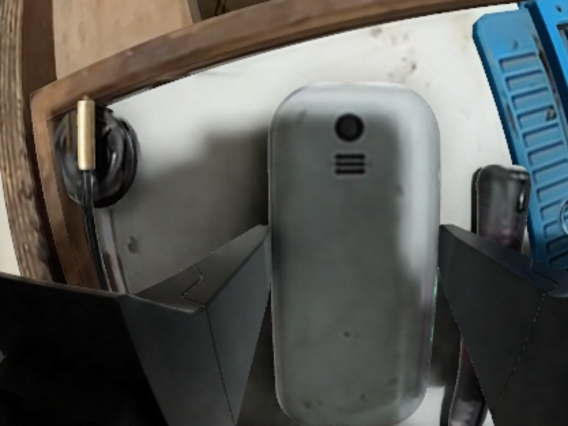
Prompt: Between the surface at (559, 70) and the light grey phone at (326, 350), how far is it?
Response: 4.9 inches.

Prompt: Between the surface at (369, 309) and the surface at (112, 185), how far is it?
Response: 3.7 inches.

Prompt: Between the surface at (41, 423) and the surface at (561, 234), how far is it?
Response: 5.9 inches.

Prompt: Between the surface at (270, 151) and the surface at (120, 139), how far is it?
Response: 2.1 inches.

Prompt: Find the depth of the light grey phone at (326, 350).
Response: 4.2 inches.

